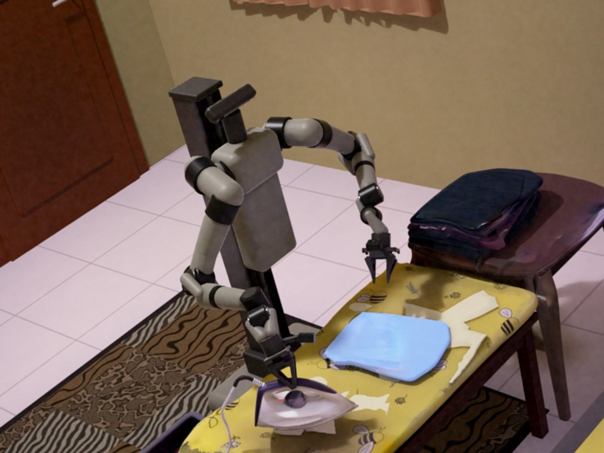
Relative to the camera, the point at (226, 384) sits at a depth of 392 cm.
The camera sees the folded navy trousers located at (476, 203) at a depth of 367 cm.
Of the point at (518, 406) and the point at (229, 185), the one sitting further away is the point at (518, 406).
